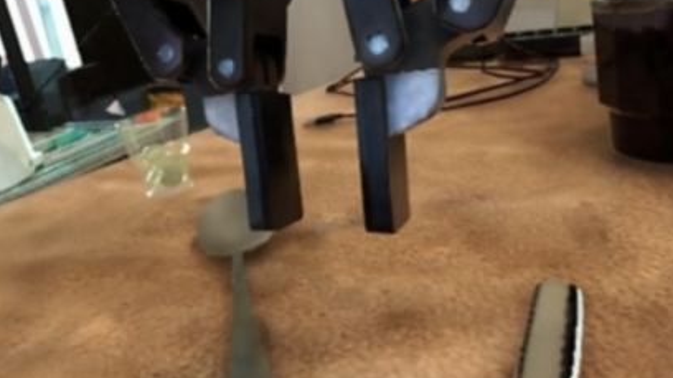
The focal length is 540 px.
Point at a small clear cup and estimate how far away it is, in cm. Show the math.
Position in the image: (167, 164)
Edge pixels: (132, 162), (189, 143)
Span in pixels = sqrt((189 - 132)^2 + (162 - 143)^2) = 60 px
Physical span ≈ 4.2 cm
Depth = focal length * physical span / span in pixels = 540 * 4.2 / 60 = 37.8 cm
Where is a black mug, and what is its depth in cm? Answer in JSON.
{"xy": [670, 51], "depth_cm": 25.7}
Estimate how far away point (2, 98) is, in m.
0.593
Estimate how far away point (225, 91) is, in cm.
14.7
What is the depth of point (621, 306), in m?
0.187
